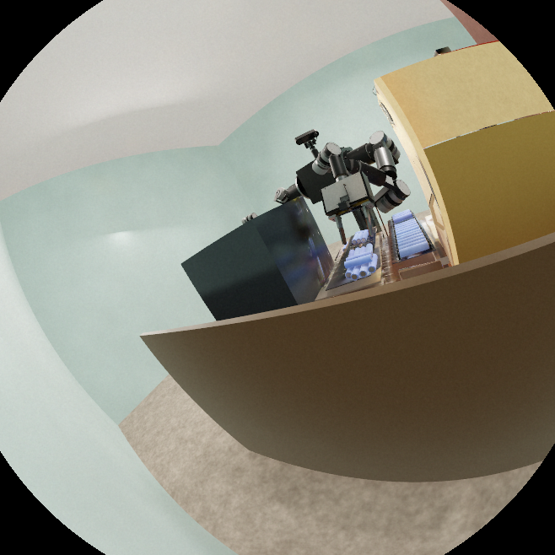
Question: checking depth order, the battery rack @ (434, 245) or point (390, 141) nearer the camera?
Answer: That's the battery rack @ (434, 245).

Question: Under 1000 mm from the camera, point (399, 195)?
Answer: yes

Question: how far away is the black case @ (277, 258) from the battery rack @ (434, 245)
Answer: Approximately 385 mm.

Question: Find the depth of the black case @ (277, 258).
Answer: Around 468 mm.

